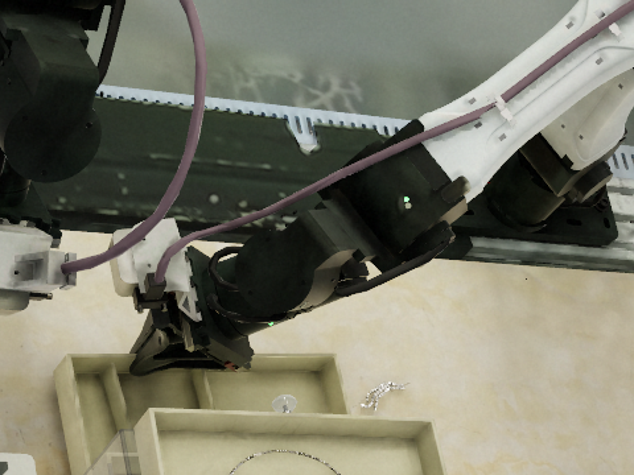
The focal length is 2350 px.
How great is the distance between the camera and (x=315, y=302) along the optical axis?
5.272 ft

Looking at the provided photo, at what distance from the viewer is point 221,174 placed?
1.928 meters

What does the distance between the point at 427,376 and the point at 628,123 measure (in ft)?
1.472

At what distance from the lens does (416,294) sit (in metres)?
1.952

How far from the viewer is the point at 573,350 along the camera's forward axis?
199.7 centimetres

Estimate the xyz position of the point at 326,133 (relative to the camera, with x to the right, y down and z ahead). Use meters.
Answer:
(0.008, -0.089, 2.003)

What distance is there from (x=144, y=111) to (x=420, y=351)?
0.300 meters

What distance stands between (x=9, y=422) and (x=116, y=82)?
38.5 cm

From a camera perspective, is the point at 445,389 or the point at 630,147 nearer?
the point at 445,389

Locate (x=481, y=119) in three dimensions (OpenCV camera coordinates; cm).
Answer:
(11.4, -8.2, 162.3)

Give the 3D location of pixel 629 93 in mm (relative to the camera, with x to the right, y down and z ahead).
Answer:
(238, -110, 1783)

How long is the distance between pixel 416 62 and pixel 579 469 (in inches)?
17.19

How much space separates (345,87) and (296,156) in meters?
0.148

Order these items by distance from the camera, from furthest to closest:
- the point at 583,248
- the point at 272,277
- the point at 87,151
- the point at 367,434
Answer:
the point at 583,248, the point at 367,434, the point at 272,277, the point at 87,151

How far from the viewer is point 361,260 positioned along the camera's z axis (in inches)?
63.33

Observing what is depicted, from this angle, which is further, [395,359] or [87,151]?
[395,359]

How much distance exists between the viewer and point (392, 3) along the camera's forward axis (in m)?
2.184

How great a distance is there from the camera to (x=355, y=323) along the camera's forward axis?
1.906 meters

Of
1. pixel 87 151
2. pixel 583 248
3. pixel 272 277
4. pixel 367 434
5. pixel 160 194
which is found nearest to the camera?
pixel 87 151

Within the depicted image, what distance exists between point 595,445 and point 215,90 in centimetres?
44.5

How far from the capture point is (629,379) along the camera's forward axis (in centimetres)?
200.7

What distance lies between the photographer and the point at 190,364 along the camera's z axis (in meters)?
1.746

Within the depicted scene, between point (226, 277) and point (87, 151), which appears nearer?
point (87, 151)
